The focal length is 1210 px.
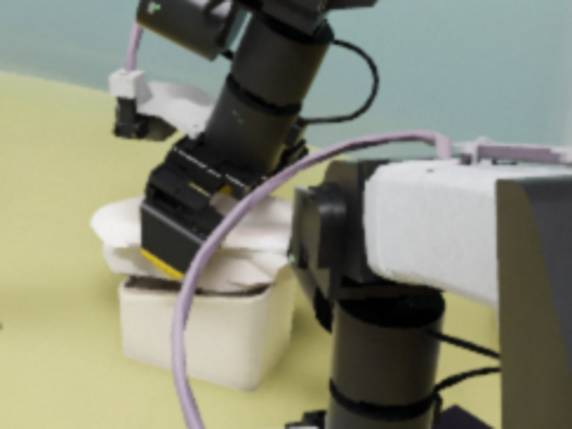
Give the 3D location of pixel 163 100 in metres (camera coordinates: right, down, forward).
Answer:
(-0.089, -0.083, 0.873)

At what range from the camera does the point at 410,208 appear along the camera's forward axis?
539 millimetres

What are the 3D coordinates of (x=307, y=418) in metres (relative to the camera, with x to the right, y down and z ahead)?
(0.011, 0.119, 0.720)

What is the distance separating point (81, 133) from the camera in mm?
1302

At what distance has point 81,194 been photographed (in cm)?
117.5

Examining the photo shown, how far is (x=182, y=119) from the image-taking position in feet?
2.80

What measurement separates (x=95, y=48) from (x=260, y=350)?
1.04 m

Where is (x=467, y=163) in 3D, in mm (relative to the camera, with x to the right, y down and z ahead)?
(77, -22, 532)

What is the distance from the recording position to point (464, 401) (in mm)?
923

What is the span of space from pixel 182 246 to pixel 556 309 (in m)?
0.49

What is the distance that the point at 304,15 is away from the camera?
2.507ft

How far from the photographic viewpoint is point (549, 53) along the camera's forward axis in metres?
1.51

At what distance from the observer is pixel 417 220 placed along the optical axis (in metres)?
0.53

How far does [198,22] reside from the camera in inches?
31.49
